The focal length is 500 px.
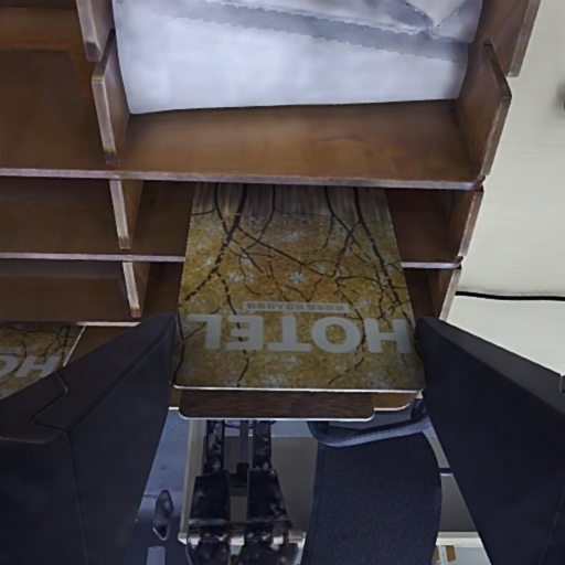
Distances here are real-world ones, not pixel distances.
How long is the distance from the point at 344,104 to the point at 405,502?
1.18 meters

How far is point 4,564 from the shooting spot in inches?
1.86

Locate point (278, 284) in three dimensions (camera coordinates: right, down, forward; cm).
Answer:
(-0.1, 0.0, 11.9)

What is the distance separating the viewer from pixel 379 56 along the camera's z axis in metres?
0.13

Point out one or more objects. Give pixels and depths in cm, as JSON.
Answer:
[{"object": "card", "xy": [254, 269], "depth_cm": 12.1}]

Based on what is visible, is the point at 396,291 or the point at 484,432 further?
the point at 396,291

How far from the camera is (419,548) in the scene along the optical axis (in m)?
1.11

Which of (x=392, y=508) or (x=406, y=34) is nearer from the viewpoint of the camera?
(x=406, y=34)

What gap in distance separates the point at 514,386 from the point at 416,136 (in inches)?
3.45

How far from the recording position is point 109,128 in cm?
12.3

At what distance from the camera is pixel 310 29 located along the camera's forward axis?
0.13m

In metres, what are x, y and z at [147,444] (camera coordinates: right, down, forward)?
(-0.024, 0.029, 0.088)

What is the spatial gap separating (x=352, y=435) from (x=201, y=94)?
911mm

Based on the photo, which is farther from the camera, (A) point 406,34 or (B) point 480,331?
(B) point 480,331

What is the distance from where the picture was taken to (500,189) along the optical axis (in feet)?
0.91

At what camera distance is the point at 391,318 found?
11.4 centimetres

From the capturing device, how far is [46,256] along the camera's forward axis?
5.65 inches

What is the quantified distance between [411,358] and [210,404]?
0.193ft
